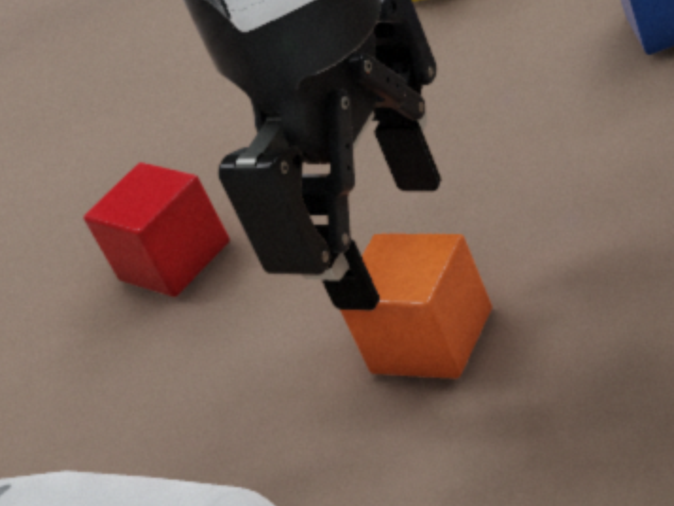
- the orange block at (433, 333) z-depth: 74.8 centimetres
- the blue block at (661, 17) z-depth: 89.2 centimetres
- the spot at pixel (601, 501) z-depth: 68.1 centimetres
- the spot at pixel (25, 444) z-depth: 84.4 centimetres
